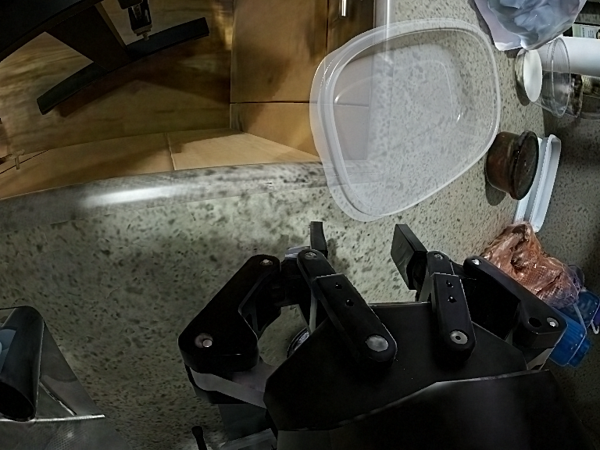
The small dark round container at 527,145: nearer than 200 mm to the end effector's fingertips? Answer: No
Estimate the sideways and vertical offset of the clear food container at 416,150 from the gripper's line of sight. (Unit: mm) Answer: Right: 89 mm / up: 30 mm
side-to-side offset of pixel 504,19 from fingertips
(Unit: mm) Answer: Right: 221 mm
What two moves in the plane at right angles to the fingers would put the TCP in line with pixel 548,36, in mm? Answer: Right: 294 mm / up: 211 mm
